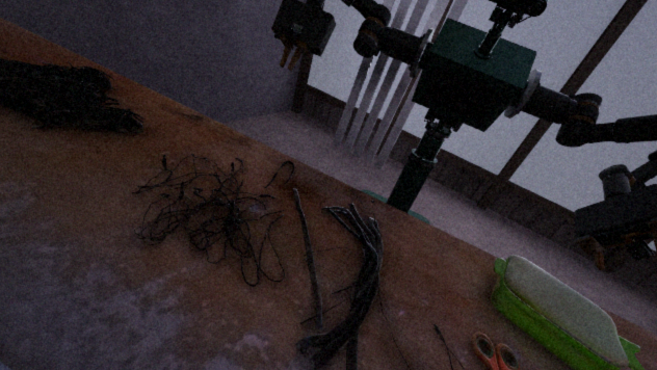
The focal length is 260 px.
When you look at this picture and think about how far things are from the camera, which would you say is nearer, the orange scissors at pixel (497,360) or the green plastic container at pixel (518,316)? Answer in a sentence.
It's the orange scissors.
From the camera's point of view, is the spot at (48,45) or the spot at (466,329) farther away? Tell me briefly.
Looks like the spot at (48,45).
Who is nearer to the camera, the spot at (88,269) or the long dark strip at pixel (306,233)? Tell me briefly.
the spot at (88,269)
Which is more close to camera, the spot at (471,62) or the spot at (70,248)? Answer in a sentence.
The spot at (70,248) is the nearer one.
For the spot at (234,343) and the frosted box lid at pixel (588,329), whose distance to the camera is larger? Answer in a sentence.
The frosted box lid at pixel (588,329) is the more distant one.
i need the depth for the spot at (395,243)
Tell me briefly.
Around 0.455 m.
